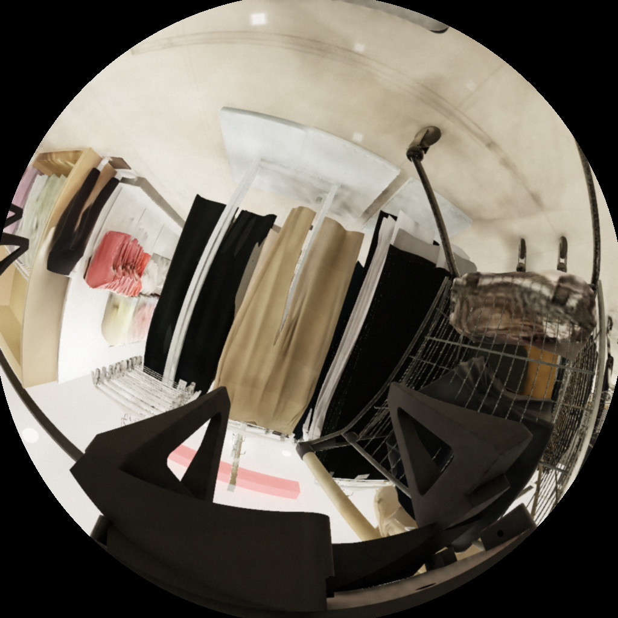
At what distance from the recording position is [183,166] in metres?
1.132

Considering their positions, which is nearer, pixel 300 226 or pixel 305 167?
pixel 300 226

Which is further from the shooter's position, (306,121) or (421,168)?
(306,121)

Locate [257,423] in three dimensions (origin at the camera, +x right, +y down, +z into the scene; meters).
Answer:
(-0.191, 0.424, 0.717)

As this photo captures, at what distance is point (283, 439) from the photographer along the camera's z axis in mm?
743

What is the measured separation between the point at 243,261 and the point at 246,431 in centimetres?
72.6

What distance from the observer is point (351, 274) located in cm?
77.1

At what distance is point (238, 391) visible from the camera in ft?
2.318

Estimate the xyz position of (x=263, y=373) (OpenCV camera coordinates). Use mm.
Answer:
(-161, 226, 734)

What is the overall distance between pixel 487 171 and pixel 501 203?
0.584ft

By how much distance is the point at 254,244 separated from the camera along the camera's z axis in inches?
36.80

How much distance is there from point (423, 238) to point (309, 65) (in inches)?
29.30

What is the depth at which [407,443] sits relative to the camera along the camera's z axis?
8.3 centimetres

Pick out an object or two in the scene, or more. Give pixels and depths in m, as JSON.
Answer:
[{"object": "beige trousers", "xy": [251, 375], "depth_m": 0.728}, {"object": "cart", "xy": [449, 282], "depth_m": 0.503}, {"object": "hanging clothes", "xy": [207, 326], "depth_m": 0.901}]

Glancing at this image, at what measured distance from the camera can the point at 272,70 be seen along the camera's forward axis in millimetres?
390

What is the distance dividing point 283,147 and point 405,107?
1.806ft

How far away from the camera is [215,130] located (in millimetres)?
742

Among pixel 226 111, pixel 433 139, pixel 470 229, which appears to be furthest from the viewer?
pixel 470 229
